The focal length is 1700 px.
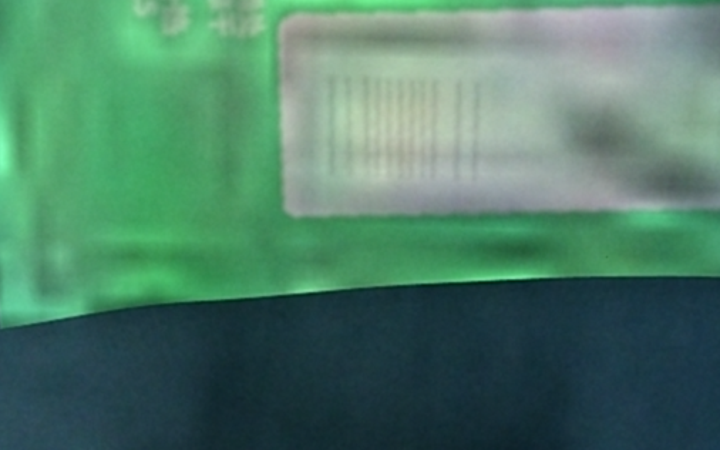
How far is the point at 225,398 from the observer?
180 millimetres

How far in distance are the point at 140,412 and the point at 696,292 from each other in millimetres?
60

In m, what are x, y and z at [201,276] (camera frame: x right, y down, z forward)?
(-0.016, 0.005, 0.173)

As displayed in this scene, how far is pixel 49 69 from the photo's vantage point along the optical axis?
0.168 meters

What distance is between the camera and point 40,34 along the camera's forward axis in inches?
6.57

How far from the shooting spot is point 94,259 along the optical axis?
173 mm

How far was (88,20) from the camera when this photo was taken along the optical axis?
16.6cm

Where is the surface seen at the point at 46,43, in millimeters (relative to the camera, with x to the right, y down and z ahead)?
(-31, -18, 167)

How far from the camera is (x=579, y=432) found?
0.591ft

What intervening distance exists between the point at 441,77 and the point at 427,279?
21 mm

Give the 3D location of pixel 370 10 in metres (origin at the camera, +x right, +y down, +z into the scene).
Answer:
(0.001, -0.021, 0.166)

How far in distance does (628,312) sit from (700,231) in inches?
0.46

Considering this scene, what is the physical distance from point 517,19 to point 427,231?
23 millimetres

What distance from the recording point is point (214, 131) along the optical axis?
16.9 cm

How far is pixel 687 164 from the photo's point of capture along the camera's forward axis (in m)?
0.171

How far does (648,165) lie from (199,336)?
4.9 cm

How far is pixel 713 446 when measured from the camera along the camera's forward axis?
0.180 m
